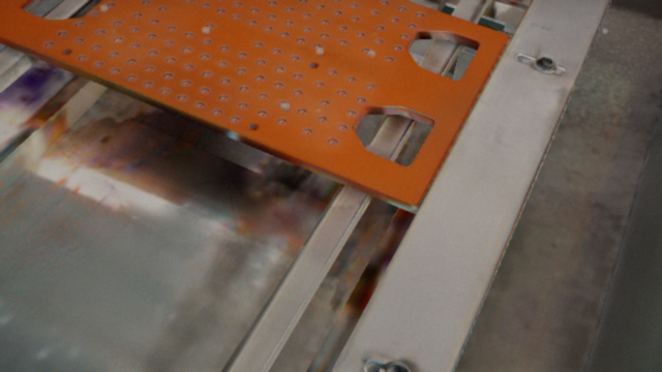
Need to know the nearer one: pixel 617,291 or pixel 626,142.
Pixel 617,291.
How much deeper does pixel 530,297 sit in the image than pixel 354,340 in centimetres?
22.6 centimetres.
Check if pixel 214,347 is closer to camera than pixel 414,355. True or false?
False.
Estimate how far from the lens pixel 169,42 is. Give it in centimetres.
69.8 centimetres.
